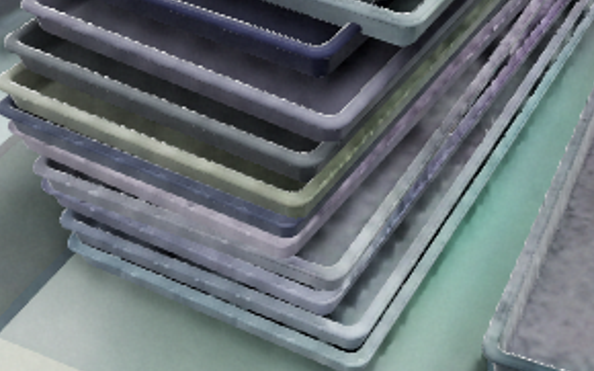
**Question:** Compute the depth of point (586, 224) in camera coordinates. Answer in cm. Round it.
**Answer:** 37

**Question:** What is the distance between the stacked flat tray near (70, 115) and point (105, 15), measured point to point in cm? Round it.
**Answer:** 5

**Question:** Say how far point (470, 310) is from point (166, 134). Answer in cm. Round it.
**Answer:** 14

**Question:** how far away is the stacked flat tray near (70, 115) from the camera in this shot
Answer in cm. Round it.
**Answer:** 33

**Question:** Depth to point (470, 310), please. Answer in cm. Round it.
**Answer:** 36

**Question:** So how far away from us is point (105, 15) in this picture in cm? Round it.
**Answer:** 36

**Question:** How much distance separates the camera from point (56, 25) in cm? Round it.
**Answer:** 34

